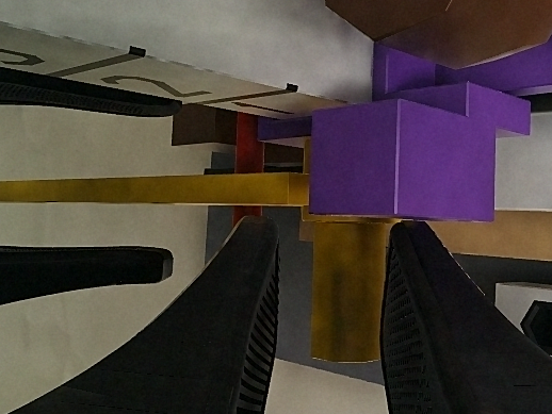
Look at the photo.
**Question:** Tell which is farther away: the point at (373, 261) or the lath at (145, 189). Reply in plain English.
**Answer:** When the point at (373, 261) and the lath at (145, 189) are compared by camera distance, the farther is the lath at (145, 189).

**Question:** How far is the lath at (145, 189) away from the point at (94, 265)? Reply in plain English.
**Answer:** The segment joining the lath at (145, 189) and the point at (94, 265) has a length of 2.0 centimeters.

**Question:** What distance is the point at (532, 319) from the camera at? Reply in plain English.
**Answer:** The z-distance from the camera to the point at (532, 319) is 16.6 centimeters.

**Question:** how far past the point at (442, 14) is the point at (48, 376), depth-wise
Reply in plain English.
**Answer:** Compared with the point at (442, 14), the point at (48, 376) is farther from the lens by 33.0 centimeters.

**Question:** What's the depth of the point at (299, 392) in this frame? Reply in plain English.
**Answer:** Along the camera's viewing axis, the point at (299, 392) is 25.5 centimeters out.

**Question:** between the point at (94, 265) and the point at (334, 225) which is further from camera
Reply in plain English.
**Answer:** Comparing the point at (334, 225) and the point at (94, 265), the more distant object is the point at (94, 265).

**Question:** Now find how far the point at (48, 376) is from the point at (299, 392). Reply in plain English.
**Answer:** The point at (299, 392) and the point at (48, 376) are 19.4 centimeters apart.

